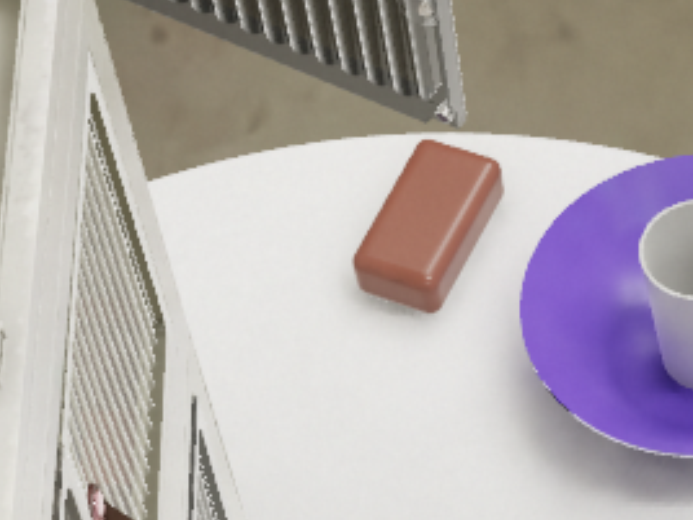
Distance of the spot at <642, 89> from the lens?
284 cm
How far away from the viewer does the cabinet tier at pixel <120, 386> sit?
136 cm
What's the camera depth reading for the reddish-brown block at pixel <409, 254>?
180 cm
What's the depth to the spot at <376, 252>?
181 cm
